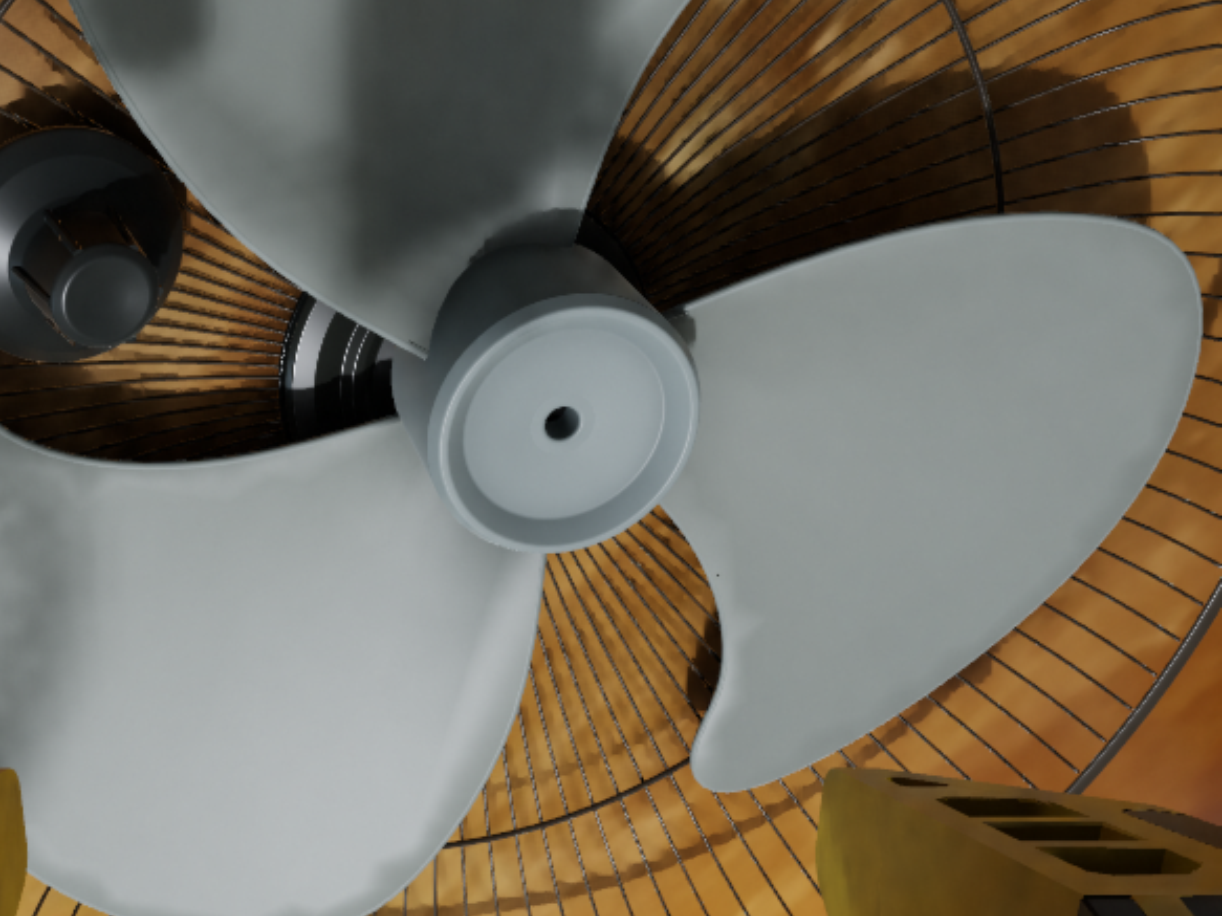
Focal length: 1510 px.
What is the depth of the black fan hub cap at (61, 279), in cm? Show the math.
True size ≈ 5.6 cm
Endpoints: (61, 126), (61, 362)
Apparent size = 362 − 126 = 236 px
Distance from the camera = focal length × true size ÷ apparent size = 1510 × 5.6 ÷ 236 = 35.8 cm
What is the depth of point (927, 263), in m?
0.368
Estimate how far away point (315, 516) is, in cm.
39.1
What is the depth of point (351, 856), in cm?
42.3
